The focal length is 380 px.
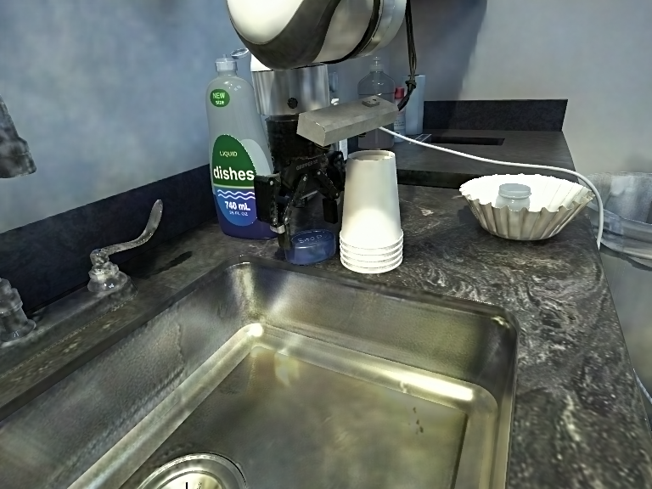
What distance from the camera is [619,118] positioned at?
121.7cm

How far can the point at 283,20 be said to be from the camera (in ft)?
0.889

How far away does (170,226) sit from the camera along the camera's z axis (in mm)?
620

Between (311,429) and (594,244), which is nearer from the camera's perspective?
(311,429)

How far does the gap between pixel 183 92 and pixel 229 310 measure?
368 millimetres

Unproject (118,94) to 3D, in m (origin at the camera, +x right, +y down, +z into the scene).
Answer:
(-0.291, -0.210, 0.527)

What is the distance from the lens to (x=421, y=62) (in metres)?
1.413

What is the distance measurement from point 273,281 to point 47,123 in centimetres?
34.6

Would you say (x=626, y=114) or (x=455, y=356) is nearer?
(x=455, y=356)

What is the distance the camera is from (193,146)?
2.167ft

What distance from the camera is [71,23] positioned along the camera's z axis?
0.462 m

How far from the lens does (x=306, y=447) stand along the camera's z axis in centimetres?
43.3

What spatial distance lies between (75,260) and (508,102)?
4.518 feet

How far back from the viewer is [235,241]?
60.4 cm

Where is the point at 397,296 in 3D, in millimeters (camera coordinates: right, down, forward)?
(91, 66, 475)

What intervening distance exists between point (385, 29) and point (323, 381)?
16.91 inches

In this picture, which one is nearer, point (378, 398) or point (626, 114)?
point (378, 398)

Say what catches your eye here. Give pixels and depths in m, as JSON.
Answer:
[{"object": "white cable", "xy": [600, 226], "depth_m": 0.813}, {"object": "white stacked cups", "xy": [373, 182], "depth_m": 0.445}]
